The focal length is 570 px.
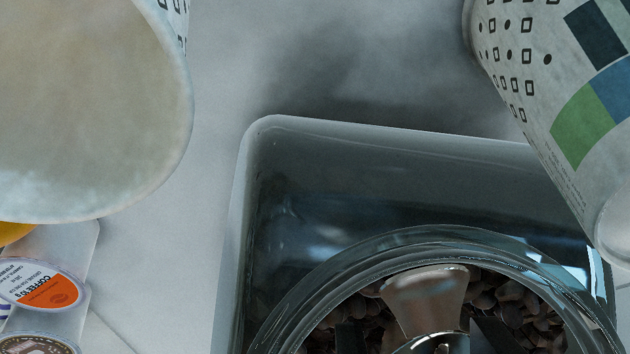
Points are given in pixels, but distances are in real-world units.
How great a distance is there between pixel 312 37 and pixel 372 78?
0.03 m

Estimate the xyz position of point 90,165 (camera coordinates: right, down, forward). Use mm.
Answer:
(-63, -3, 161)

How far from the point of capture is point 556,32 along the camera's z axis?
0.576 ft

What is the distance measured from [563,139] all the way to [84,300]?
247 millimetres

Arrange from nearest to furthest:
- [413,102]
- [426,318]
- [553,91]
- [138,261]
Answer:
[553,91] → [426,318] → [413,102] → [138,261]

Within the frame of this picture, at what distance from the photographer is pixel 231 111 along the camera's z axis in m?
0.27

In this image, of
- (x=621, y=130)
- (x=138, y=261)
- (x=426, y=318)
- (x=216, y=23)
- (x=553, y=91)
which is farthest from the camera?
(x=138, y=261)

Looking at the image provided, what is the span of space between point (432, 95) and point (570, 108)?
0.10 meters

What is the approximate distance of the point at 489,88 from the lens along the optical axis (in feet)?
0.85

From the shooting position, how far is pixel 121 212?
31.8 cm

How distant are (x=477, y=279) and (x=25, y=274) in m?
0.21

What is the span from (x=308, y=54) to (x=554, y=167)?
118 mm

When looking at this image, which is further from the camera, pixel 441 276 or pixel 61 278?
pixel 61 278

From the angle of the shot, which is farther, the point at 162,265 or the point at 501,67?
the point at 162,265

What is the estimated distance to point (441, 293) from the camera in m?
0.17

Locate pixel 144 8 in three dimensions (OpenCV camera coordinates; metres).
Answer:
(-0.032, -0.032, 0.109)

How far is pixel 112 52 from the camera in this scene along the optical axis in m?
0.19

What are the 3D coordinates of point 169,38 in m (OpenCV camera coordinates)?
(-0.029, -0.028, 0.114)

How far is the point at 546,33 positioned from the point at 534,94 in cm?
1.9

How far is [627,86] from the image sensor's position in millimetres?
149

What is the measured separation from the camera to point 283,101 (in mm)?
265

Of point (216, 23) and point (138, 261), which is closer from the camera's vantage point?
point (216, 23)

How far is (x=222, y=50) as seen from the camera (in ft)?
0.81
